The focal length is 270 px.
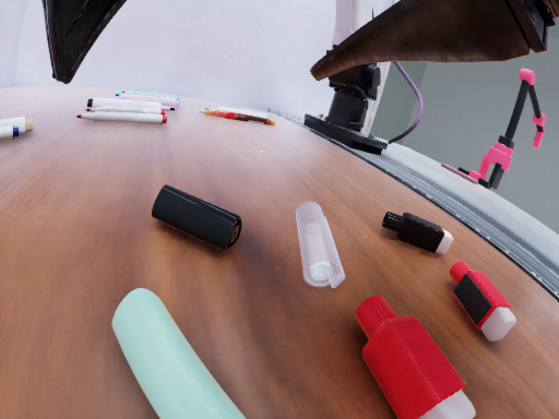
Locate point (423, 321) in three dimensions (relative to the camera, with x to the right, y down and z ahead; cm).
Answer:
(4.8, 3.8, 7.5)

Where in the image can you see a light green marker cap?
(177,383)

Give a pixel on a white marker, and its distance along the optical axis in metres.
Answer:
(161, 120), 0.223 metres

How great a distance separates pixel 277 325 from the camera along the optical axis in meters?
0.062

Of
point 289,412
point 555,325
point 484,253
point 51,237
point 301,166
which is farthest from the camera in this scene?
point 301,166

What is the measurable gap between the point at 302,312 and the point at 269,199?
74mm

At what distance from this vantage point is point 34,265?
0.050m

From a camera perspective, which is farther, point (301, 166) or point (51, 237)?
point (301, 166)

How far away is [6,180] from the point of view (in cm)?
7.5

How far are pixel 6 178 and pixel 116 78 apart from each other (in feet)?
2.026

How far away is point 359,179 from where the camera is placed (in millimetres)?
230

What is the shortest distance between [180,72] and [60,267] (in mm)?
667

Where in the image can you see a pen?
(262, 121)

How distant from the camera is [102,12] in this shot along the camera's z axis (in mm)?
122

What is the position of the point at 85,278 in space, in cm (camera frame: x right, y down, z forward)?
(-5.0, 1.8, 5.5)

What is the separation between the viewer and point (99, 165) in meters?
0.117

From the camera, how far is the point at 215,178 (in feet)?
0.462

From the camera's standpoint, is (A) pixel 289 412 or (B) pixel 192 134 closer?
(A) pixel 289 412

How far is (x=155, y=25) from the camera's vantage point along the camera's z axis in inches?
19.56

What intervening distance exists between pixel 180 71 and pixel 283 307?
681mm
